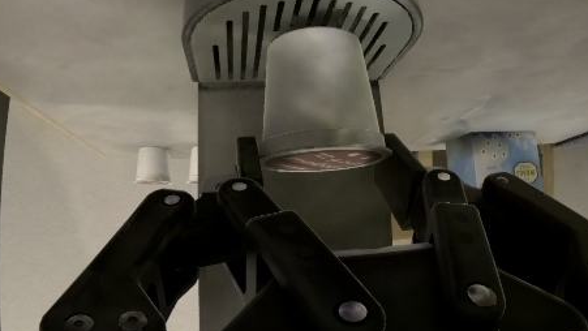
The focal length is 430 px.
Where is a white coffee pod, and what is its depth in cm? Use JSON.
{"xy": [155, 160], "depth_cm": 52.5}
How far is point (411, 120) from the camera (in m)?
0.44
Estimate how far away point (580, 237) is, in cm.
8.0
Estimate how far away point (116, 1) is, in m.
0.20
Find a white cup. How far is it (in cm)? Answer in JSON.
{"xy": [297, 116], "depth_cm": 13.8}
